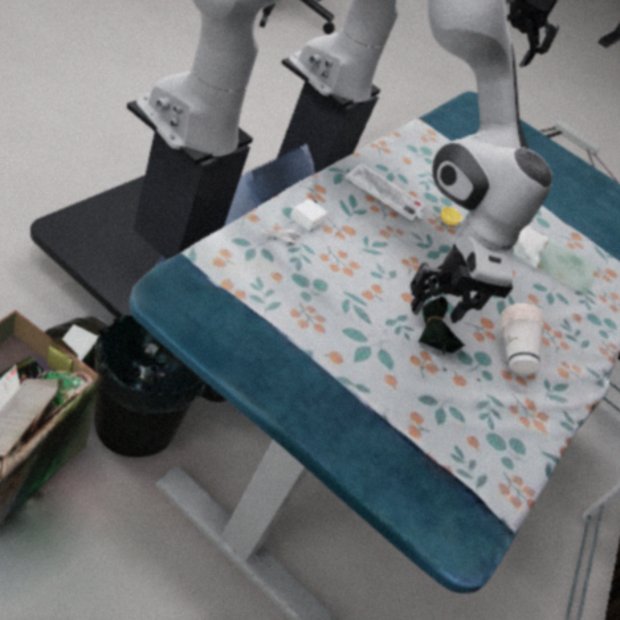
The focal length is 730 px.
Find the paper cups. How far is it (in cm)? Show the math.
Position in the image: (509, 317)
Edge pixels: (502, 316), (543, 315)
Span in pixels = √((543 - 502)² + (316 - 315)²) = 41 px
Physical span ≈ 7.1 cm
Depth = focal length × physical span / span in pixels = 730 × 7.1 / 41 = 126.4 cm
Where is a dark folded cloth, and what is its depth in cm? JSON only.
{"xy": [432, 335], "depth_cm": 126.9}
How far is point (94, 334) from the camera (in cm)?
175.6
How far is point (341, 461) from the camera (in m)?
1.060
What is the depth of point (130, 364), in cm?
170.4
